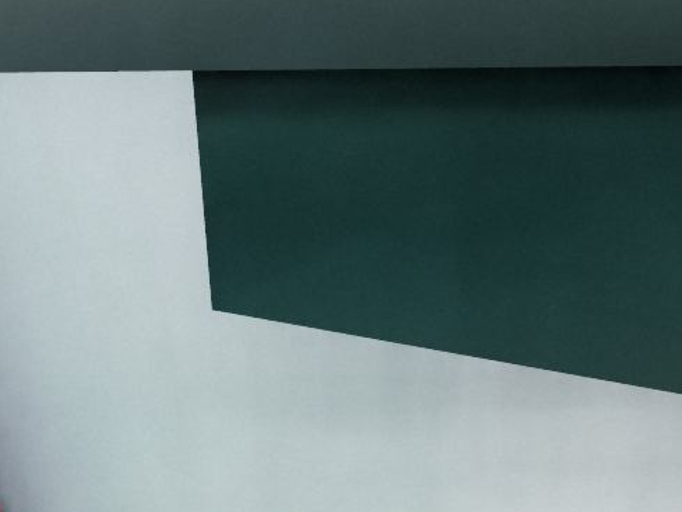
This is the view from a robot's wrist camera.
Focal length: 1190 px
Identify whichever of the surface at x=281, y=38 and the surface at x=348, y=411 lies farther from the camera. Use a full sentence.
Checking the surface at x=281, y=38 against the surface at x=348, y=411, the farther from the camera turns out to be the surface at x=348, y=411.

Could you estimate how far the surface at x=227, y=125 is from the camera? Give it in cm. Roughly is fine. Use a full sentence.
Seen from the camera, the surface at x=227, y=125 lies at a depth of 7 cm.

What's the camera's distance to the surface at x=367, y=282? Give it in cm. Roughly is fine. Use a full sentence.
Looking through the camera, the surface at x=367, y=282 is about 8 cm away.

